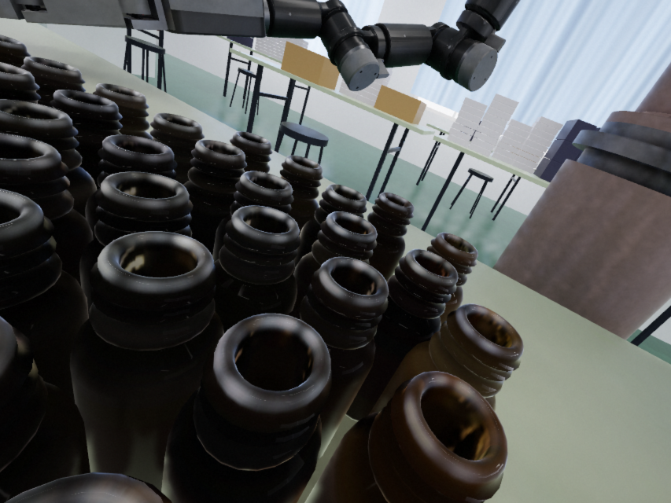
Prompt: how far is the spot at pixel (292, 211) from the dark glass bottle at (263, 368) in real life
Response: 0.080 meters

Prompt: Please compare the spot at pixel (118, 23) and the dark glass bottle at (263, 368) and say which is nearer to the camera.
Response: the dark glass bottle at (263, 368)

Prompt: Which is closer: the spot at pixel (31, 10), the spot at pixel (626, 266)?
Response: the spot at pixel (626, 266)

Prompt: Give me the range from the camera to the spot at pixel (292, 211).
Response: 0.122 meters

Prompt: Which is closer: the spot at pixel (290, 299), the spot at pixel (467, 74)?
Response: the spot at pixel (290, 299)

